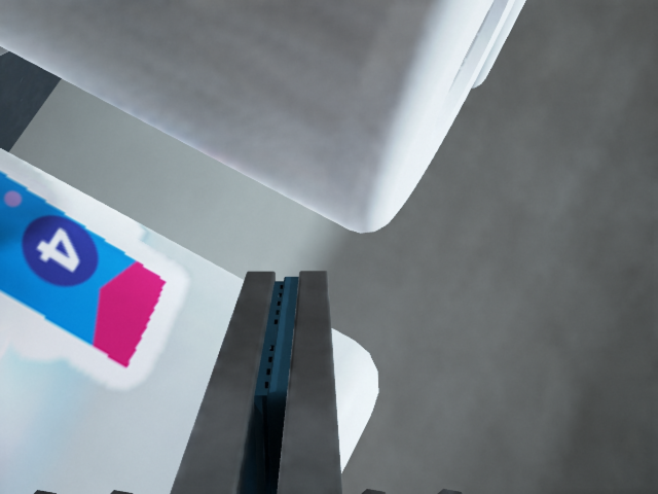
Input: Is the gripper lined up with pixel <342, 142> to within 0.02 meters?
Output: No
Input: State whether pixel <4, 303> appears left or right of the gripper.
Output: Left
Input: From the tips of the fingers, how far forward along the approach axis is pixel <342, 142> (m)?
Output: Roughly 0.015 meters
Input: The gripper needs to line up with pixel <12, 427>; what side-to-side move does that take (m)?
Output: Left: 0.093 meters
